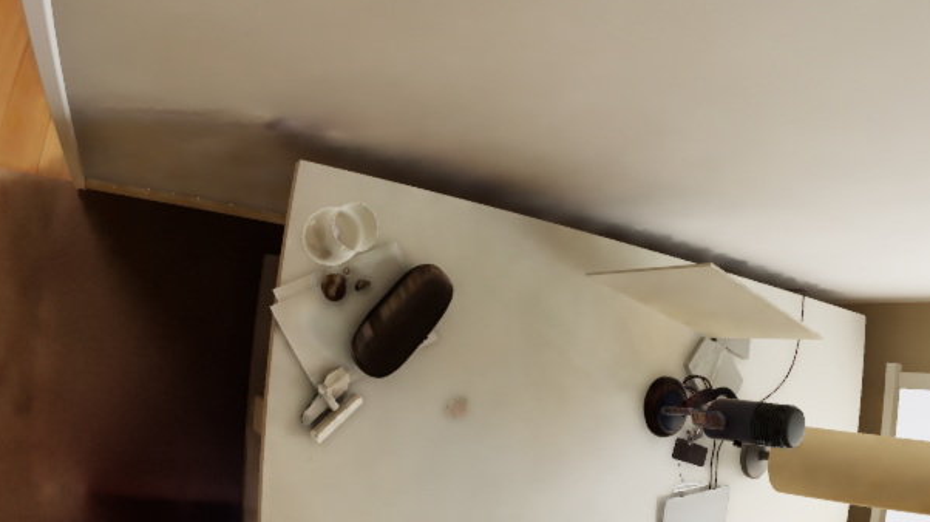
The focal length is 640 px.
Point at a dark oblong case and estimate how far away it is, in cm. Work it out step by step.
Location: (408, 309)
Endpoints: (356, 366), (446, 276)
Apparent size = √((446 - 356)² + (366 - 276)²) = 127 px
Real size ≈ 16.6 cm
Distance = focal length × real size / apparent size = 640 × 16.6 / 127 = 83.7 cm
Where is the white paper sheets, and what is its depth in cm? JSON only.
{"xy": [320, 338], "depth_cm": 76.2}
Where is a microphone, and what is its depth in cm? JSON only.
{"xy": [658, 414], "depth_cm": 112.0}
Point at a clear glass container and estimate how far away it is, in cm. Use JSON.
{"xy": [359, 226], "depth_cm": 74.7}
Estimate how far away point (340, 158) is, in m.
0.918
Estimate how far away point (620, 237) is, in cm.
131.8
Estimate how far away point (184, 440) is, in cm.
126.6
